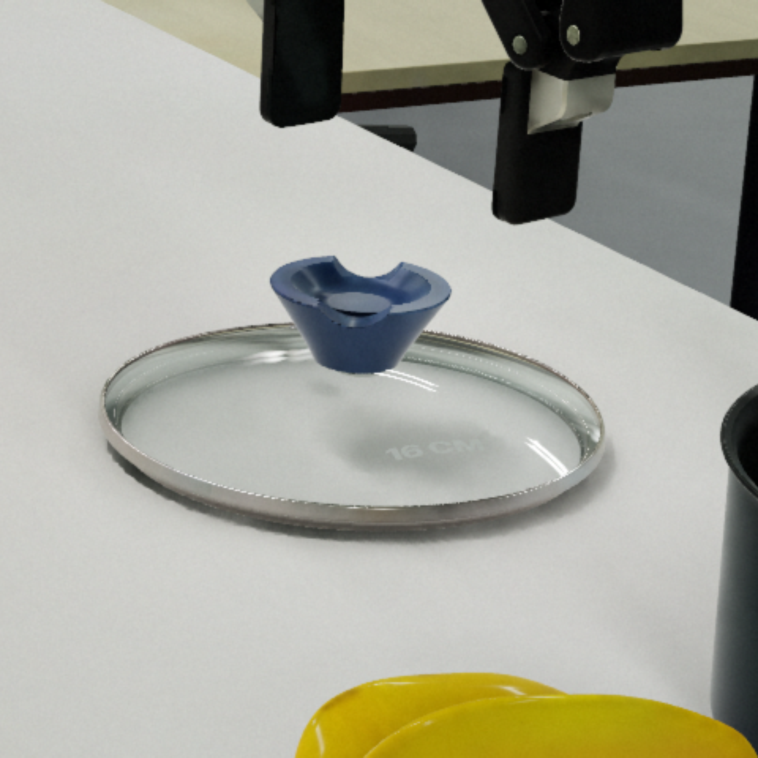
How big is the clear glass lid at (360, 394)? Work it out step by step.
Physical size ≈ 16.9 cm
Edge pixels: (112, 373), (601, 416)
Size in the image = √((601 - 112)² + (416 - 373)²) = 491 px
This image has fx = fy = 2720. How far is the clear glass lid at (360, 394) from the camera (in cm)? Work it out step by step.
Distance from the camera = focal length · physical size / size in the image = 2720 · 16.9 / 491 = 93.6 cm
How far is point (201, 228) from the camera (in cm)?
113.5
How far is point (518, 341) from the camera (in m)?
1.04
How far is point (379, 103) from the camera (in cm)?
165.6
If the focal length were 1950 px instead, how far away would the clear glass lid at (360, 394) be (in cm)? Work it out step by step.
Distance from the camera = focal length · physical size / size in the image = 1950 · 16.9 / 491 = 67.1 cm
